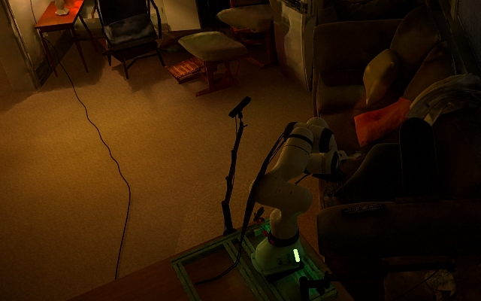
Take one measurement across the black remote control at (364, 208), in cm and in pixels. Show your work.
Actual span ≈ 20.8 cm
Opposite edges: (340, 212), (386, 206)
Apparent span = √((386 − 340)² + (212 − 206)²) = 46 px
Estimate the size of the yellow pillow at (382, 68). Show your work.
Actual span ≈ 32.8 cm
Opposite edges: (366, 95), (393, 52)
Apparent span = √((393 − 366)² + (95 − 52)²) = 51 px
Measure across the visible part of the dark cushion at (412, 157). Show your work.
Actual span ≈ 16.7 cm
Opposite edges: (400, 157), (436, 158)
Apparent span = √((436 − 400)² + (158 − 157)²) = 36 px
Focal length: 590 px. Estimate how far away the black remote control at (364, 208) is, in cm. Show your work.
Depth = focal length × actual span ÷ apparent span = 590 × 20.8 ÷ 46 = 266.8 cm
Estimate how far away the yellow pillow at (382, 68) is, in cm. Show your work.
Depth = focal length × actual span ÷ apparent span = 590 × 32.8 ÷ 51 = 379.5 cm
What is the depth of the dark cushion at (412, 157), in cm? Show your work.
Depth = focal length × actual span ÷ apparent span = 590 × 16.7 ÷ 36 = 273.7 cm
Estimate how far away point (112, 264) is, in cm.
367.6
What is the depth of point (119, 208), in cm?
410.1
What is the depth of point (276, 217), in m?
2.33
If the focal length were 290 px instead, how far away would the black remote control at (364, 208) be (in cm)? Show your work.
Depth = focal length × actual span ÷ apparent span = 290 × 20.8 ÷ 46 = 131.1 cm
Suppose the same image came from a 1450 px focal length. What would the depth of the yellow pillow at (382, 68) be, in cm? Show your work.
Depth = focal length × actual span ÷ apparent span = 1450 × 32.8 ÷ 51 = 932.5 cm
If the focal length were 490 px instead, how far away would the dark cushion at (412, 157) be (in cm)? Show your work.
Depth = focal length × actual span ÷ apparent span = 490 × 16.7 ÷ 36 = 227.3 cm
